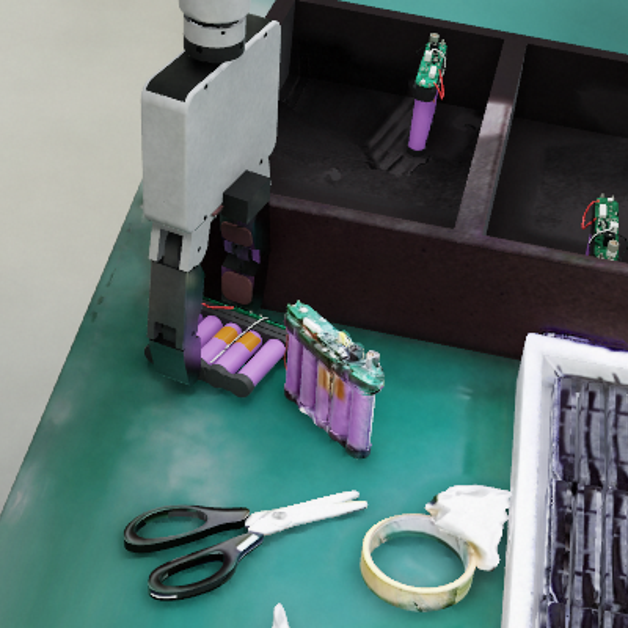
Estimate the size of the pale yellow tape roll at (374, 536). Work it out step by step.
Actual size: about 8.6 cm
Edge pixels: (361, 553), (473, 572)
Size in pixels = sqrt((473 - 361)^2 + (572 - 553)^2) = 114 px
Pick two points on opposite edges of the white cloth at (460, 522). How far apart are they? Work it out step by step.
Actual size: about 5.5 cm
Edge pixels: (433, 517), (502, 531)
Size in pixels = sqrt((502 - 433)^2 + (531 - 517)^2) = 70 px
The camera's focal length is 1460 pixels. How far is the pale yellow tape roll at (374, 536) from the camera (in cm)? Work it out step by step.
Depth = focal length * actual size / size in pixels = 1460 * 8.6 / 114 = 110.1 cm
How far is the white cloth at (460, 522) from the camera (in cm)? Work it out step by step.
Depth = focal length * actual size / size in pixels = 1460 * 5.5 / 70 = 114.7 cm
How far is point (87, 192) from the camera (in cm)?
290.0
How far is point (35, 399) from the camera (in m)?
2.38
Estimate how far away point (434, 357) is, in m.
1.35
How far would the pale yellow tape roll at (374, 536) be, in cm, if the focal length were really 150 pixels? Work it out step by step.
Depth = focal length * actual size / size in pixels = 150 * 8.6 / 114 = 11.3 cm
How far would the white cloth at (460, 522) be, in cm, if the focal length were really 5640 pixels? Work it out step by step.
Depth = focal length * actual size / size in pixels = 5640 * 5.5 / 70 = 443.1 cm
